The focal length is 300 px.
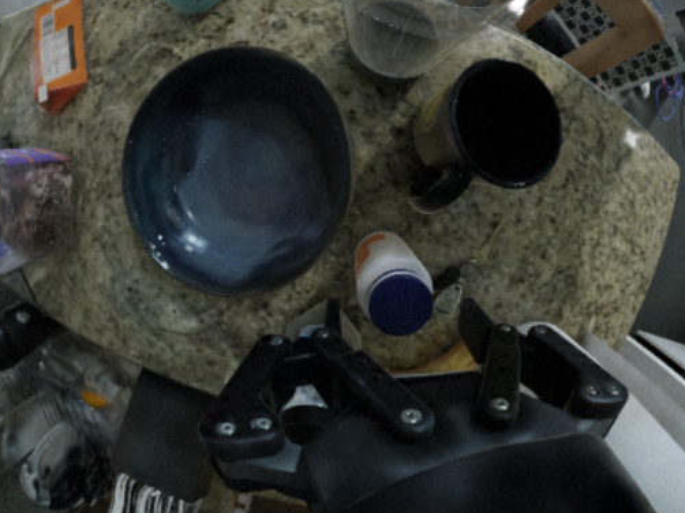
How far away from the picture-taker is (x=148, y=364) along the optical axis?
1.041 ft

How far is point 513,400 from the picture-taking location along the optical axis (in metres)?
0.069

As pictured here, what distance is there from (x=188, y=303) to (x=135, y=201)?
129mm

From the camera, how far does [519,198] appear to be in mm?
256

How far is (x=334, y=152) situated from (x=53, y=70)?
1.185ft

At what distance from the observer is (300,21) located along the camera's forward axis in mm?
213

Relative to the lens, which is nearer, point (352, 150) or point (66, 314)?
point (352, 150)

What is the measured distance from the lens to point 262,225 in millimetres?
257

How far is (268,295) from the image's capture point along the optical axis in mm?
286

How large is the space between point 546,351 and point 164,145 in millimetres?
301

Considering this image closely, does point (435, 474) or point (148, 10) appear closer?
point (435, 474)

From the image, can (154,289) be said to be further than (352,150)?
Yes

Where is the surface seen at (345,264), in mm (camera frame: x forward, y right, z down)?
(276, 3, 7)

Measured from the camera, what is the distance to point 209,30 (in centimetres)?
21.3

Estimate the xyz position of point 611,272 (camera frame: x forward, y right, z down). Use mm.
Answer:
(276, 344, 19)

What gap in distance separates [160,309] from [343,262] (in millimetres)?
213

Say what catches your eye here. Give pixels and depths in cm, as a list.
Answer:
- orange packet (60,88): 19.8 cm
- dark glazed bowl (216,165): 24.1 cm

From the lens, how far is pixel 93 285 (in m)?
0.288
